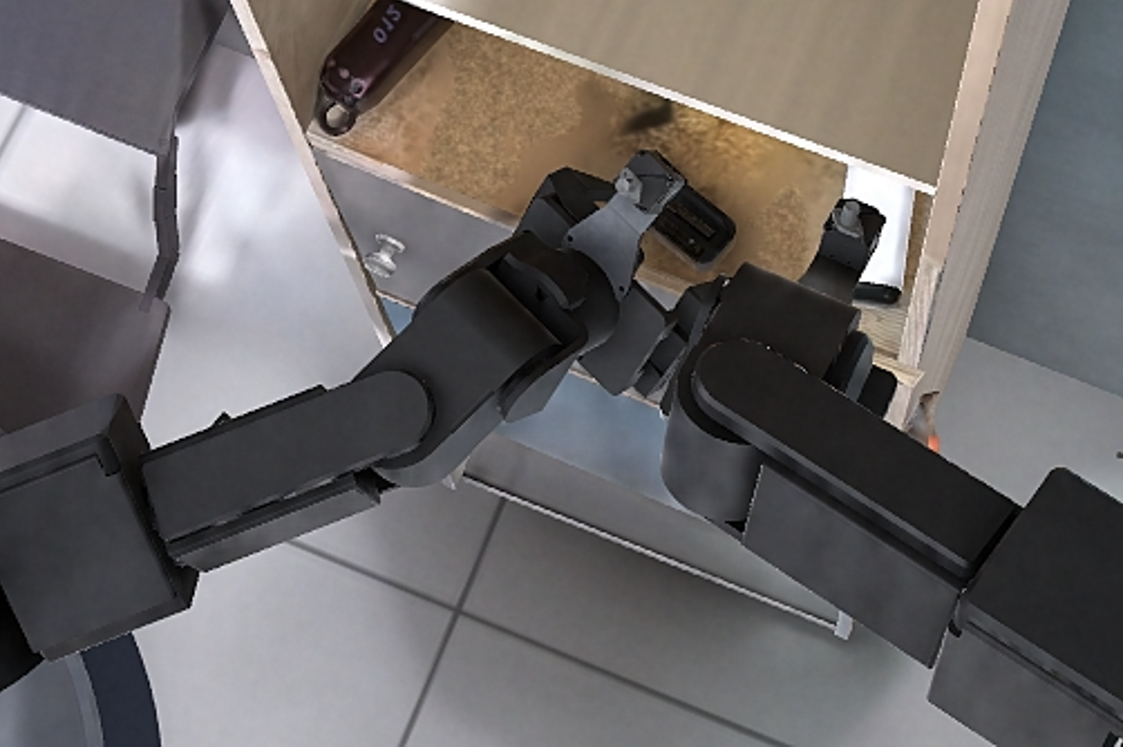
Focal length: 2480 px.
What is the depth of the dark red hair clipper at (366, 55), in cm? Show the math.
Actual size ~ 4.2 cm
Opposite edges: (346, 36), (397, 84)
Size in the image = sqrt((397 - 346)**2 + (84 - 36)**2) = 70 px
Distance = focal length * actual size / size in the image = 2480 * 4.2 / 70 = 148.8 cm
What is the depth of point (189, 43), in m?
2.166
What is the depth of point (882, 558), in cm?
103.6
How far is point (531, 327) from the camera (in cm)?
127.0
